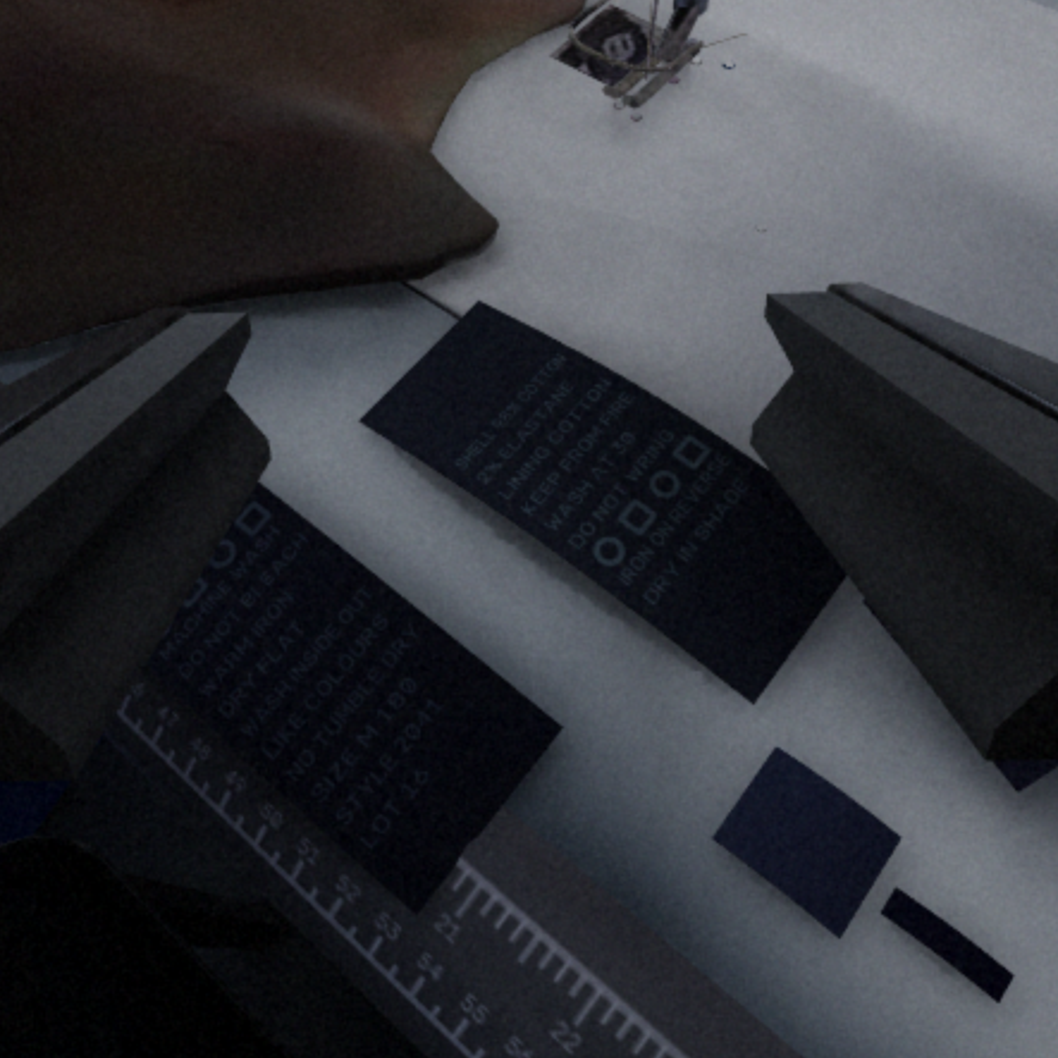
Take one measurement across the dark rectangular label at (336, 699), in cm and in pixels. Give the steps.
True size ≈ 4.0 cm
Edges: (270, 781), (412, 605)
Size in pixels = √((412 − 270)² + (781 − 605)²) = 226 px
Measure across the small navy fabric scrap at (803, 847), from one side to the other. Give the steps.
True size ≈ 2.0 cm
Edges: (775, 885), (844, 793)
Size in pixels = √((844 − 775)² + (885 − 793)²) = 115 px
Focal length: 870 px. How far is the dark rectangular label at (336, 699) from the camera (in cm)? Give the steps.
Depth = focal length × true size / size in pixels = 870 × 4.0 / 226 = 15.4 cm
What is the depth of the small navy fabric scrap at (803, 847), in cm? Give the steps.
Depth = focal length × true size / size in pixels = 870 × 2.0 / 115 = 15.1 cm
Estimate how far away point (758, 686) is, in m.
0.156
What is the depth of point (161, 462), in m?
0.089
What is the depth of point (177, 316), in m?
0.103
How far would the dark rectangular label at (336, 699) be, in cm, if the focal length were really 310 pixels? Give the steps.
Depth = focal length × true size / size in pixels = 310 × 4.0 / 226 = 5.5 cm
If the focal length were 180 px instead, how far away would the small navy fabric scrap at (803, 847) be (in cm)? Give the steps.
Depth = focal length × true size / size in pixels = 180 × 2.0 / 115 = 3.1 cm
